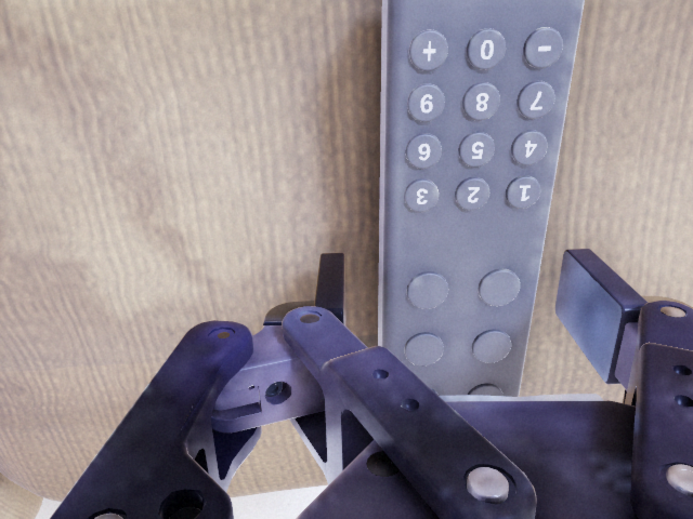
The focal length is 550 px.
far object the spot at pixel x=302, y=425 vs the spot at pixel x=222, y=245 ... the spot at pixel x=222, y=245
Euclidean distance the spot at pixel x=222, y=245 to the spot at pixel x=443, y=71 ... 0.09 meters
3D dist the spot at pixel x=153, y=51 to the spot at pixel x=302, y=425 ... 0.11 meters
depth at the spot at pixel x=626, y=156 ... 0.17 meters
Distance (the spot at pixel x=626, y=156, the spot at pixel x=471, y=140) ... 0.06 meters
the spot at pixel x=561, y=36 distance to camera ... 0.12 meters
